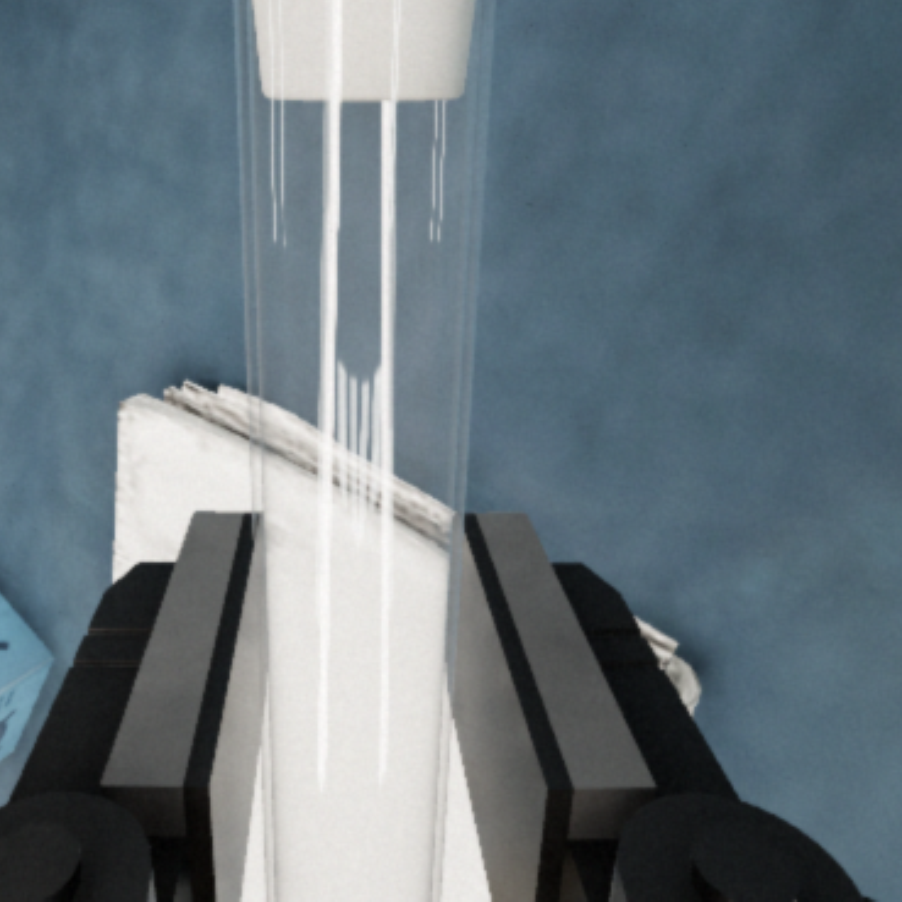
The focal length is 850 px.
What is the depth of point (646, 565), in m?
0.177
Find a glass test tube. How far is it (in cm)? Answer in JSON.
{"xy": [333, 116], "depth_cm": 5.8}
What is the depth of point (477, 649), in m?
0.073
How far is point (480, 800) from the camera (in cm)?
7.2
